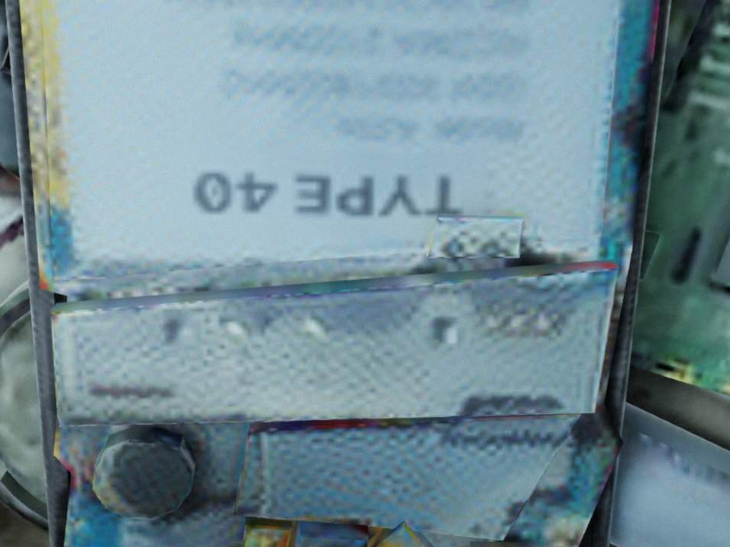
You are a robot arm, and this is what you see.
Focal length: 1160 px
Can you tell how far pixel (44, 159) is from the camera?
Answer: 0.112 m
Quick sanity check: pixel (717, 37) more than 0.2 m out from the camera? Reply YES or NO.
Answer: NO
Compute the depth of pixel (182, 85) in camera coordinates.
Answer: 0.110 m
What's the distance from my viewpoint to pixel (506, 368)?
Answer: 0.119 m
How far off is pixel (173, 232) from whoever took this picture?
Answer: 0.115 m
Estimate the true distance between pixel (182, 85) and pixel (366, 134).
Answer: 0.018 m
